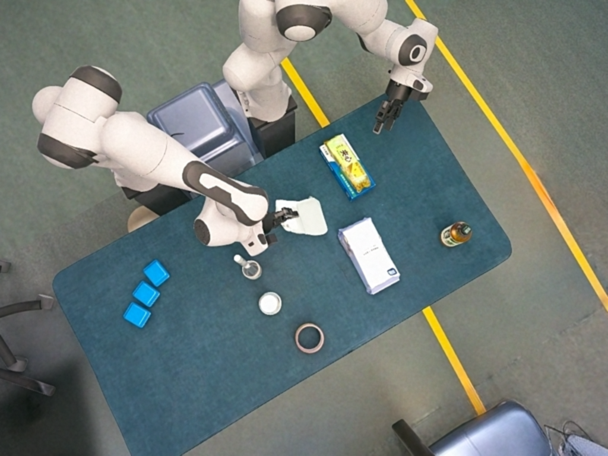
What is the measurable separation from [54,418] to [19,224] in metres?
0.960

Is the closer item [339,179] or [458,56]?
[339,179]

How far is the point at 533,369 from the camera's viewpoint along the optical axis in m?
2.284

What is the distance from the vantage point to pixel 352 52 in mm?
2530

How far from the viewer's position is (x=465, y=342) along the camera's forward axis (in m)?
2.299

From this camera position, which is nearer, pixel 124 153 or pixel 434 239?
pixel 124 153

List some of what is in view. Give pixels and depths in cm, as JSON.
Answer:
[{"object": "white tissue pack", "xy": [364, 239], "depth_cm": 150.3}, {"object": "yellow biscuit pack", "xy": [357, 178], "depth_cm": 155.2}, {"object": "swivel chair", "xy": [4, 312], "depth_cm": 216.5}, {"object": "white paper cup", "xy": [269, 300], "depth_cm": 150.0}, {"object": "drink bottle", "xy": [454, 239], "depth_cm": 148.4}, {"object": "snack bag", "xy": [309, 215], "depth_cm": 148.9}]

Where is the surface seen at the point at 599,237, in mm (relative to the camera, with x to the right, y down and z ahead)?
(1506, 50, 2394)

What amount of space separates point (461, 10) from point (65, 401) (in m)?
2.851

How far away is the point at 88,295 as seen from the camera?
1.570m

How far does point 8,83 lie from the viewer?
2.468 meters

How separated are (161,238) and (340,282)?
24.77 inches

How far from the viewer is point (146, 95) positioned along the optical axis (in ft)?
8.107

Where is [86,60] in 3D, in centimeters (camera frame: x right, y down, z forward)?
(-115.5, -89.0, 249.6)

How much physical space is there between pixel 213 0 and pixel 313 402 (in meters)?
2.165

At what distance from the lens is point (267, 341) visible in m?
1.556

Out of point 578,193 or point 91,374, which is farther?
point 578,193

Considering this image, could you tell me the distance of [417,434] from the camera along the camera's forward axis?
222.7 centimetres
